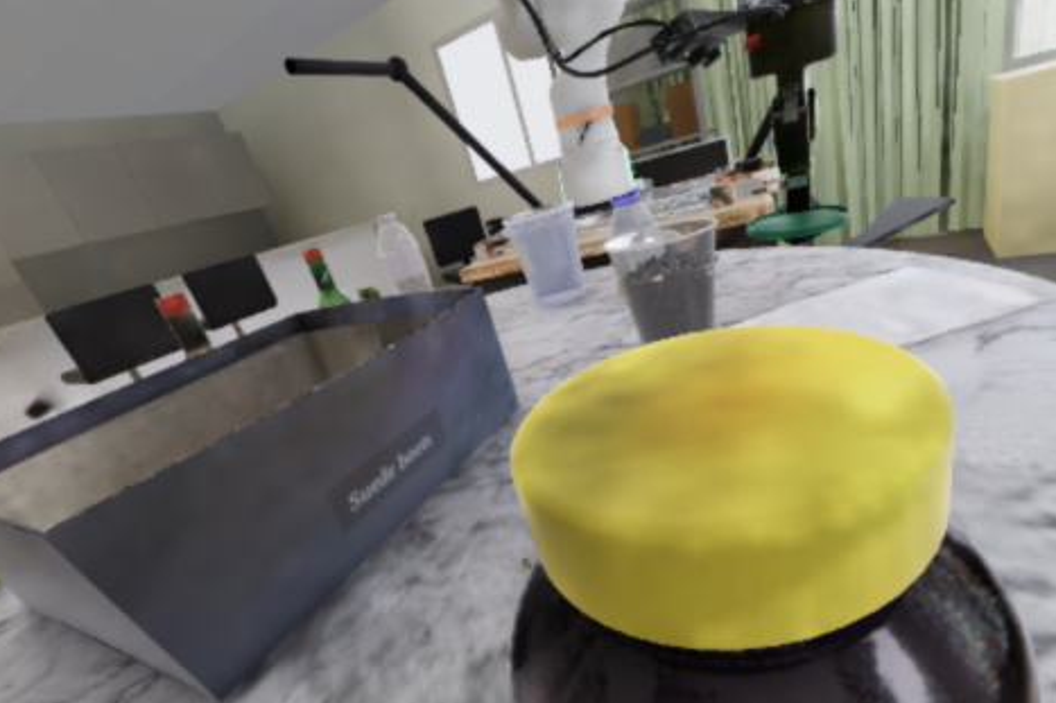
Judging from the image, the translucent plastic container at pixel (555, 240) is about 135mm long.
The real width of the translucent plastic container at pixel (555, 240) is roughly 89mm.
